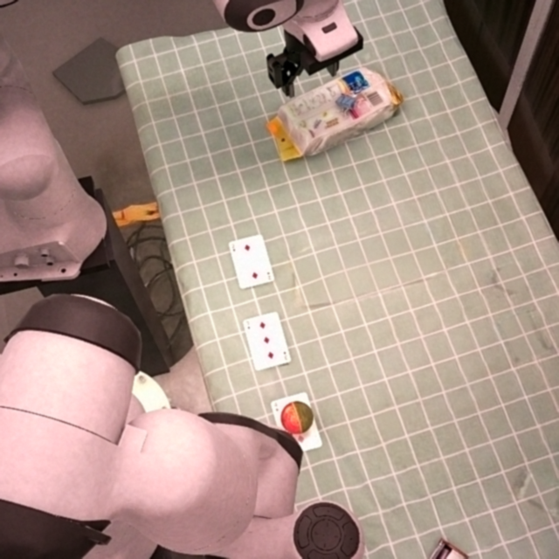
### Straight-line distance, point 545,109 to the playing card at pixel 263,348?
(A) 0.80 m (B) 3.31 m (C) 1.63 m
A

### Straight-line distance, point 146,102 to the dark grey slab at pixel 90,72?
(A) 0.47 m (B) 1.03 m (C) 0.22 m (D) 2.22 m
B

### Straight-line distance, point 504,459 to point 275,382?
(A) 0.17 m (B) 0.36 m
B

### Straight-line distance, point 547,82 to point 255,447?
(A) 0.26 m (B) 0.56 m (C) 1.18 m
C

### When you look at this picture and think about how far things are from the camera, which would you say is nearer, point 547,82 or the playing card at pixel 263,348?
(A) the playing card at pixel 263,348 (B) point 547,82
A

